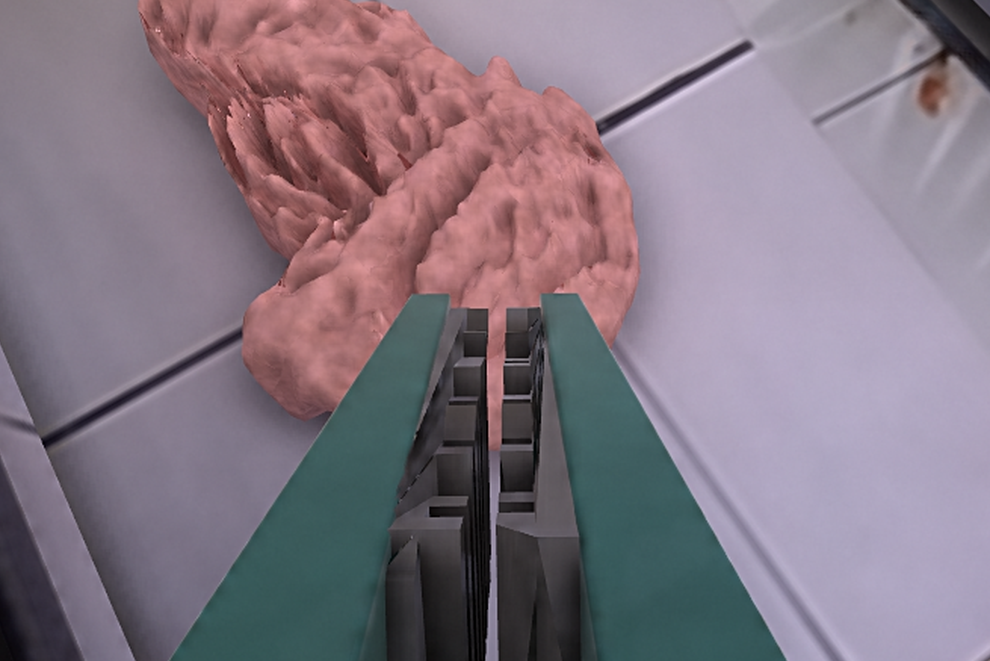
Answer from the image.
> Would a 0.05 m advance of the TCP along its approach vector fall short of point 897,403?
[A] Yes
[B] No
A
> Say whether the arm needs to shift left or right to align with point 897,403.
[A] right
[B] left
A
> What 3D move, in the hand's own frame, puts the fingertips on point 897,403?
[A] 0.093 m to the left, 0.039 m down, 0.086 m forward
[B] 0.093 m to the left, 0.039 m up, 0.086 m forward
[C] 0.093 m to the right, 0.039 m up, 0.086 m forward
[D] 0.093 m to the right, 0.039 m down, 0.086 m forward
D
